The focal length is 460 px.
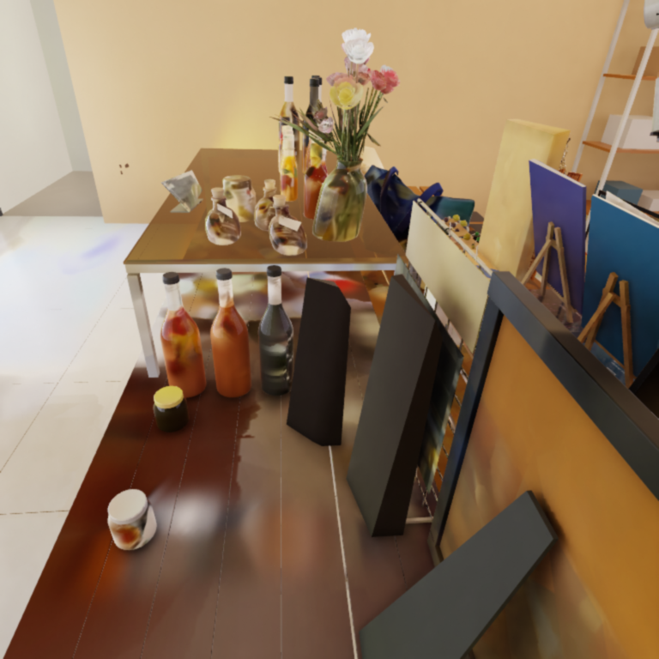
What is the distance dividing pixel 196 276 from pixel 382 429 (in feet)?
3.56

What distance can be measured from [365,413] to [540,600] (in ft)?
1.23

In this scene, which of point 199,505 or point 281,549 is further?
point 199,505

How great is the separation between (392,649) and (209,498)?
400mm

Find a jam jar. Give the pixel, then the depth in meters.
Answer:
[122,523], 0.695 meters

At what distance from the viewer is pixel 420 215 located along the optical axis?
74.3 cm

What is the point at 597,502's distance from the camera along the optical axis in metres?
0.35

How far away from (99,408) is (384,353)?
148.3 centimetres

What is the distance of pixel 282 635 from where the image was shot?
24.83 inches

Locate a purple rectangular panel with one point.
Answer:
[566, 198]

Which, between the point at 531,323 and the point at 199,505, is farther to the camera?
the point at 199,505

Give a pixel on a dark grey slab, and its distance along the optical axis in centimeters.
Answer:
(384, 489), 70.2 centimeters

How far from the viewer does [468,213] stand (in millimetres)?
1262

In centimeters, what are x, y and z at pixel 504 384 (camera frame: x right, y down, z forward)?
(19.2, 6.0, 49.7)

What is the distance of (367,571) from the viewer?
2.339ft

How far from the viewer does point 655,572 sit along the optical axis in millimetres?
298

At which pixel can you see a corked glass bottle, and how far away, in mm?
(286, 235), 979 mm

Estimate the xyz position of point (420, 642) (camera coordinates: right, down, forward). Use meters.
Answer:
(0.102, 0.351, 0.511)

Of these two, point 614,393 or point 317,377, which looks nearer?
point 614,393

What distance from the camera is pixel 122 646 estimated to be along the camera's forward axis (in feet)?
2.01

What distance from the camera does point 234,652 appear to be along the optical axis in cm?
61.1
